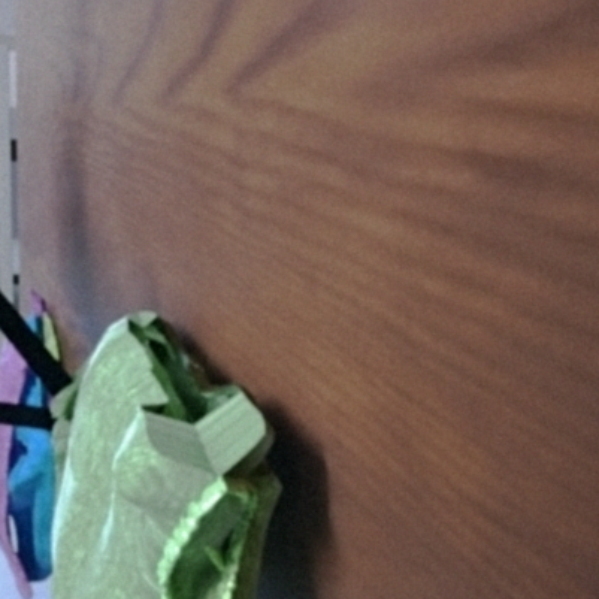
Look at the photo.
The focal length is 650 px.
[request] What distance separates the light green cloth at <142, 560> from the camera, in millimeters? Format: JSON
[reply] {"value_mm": 174}
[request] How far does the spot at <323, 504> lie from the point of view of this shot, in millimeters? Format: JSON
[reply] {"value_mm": 187}
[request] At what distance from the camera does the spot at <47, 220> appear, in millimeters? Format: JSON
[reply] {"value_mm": 720}
